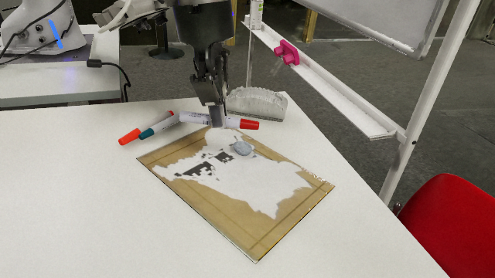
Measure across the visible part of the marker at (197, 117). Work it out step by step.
Actual size: about 4.7 cm
Edge pixels: (179, 115), (210, 119)
Size in the image = sqrt((210 - 179)^2 + (119 - 115)^2) = 31 px
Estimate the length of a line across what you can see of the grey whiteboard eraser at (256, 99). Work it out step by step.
Actual size: about 7.3 cm
Edge pixels: (254, 117), (259, 87)
Size in the image = sqrt((259 - 254)^2 + (117 - 87)^2) = 30 px
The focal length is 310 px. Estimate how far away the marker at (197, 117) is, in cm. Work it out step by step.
Depth = focal length * actual size / size in the image = 310 * 4.7 / 31 = 47.0 cm
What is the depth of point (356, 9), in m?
0.891
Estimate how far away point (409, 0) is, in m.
0.712
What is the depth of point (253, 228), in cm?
44.0
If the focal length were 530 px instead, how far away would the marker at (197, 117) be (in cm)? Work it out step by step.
Depth = focal length * actual size / size in the image = 530 * 4.7 / 31 = 80.4 cm
